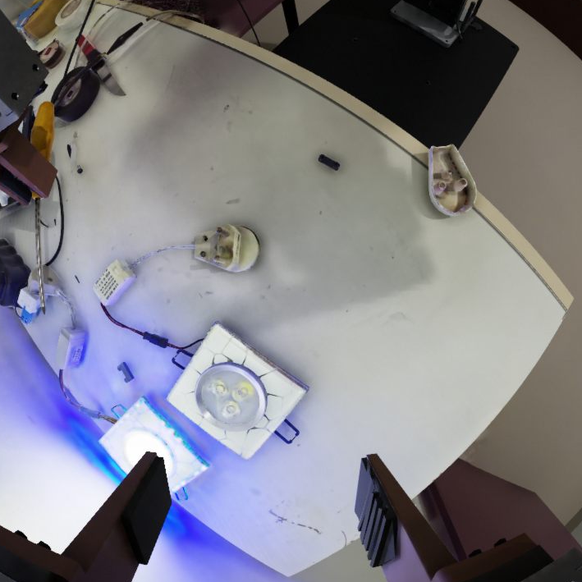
**If I'm looking through this camera, how far away is the unlit square spotlight @ x=252, y=405?**
218 mm.

**Is the white driver box @ x=109, y=291 less than 96 mm out from the lens? Return a boolean.**
False

**Where along the depth axis is the lit square spotlight @ x=132, y=435, counting from the camera?**
234 mm.

**nearer the camera? pixel x=581, y=123 or the small open plug cover @ x=455, y=179**
The small open plug cover @ x=455, y=179.

**How far does pixel x=3, y=171 lie from the point of view of this shot?**
148 mm.

**how about pixel x=561, y=402, is it farther than 460 mm from the camera
Return a boolean.**
True

